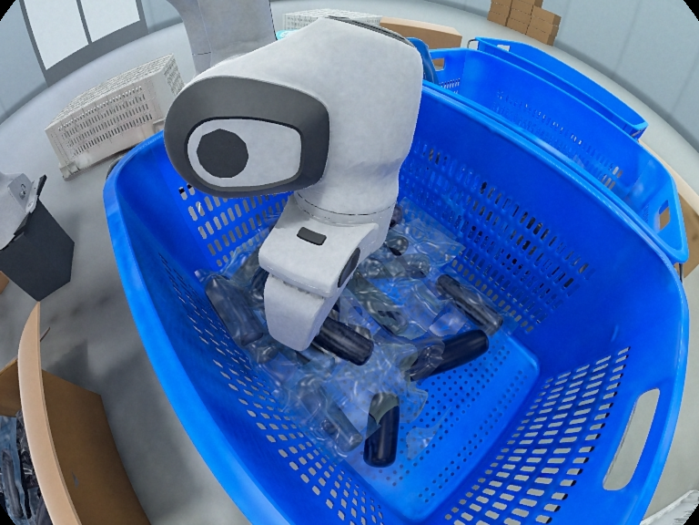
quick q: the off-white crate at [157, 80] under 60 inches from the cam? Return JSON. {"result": true}
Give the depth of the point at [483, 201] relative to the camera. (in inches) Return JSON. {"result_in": 14.9}
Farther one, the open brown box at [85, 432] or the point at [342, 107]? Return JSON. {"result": "open brown box at [85, 432]"}
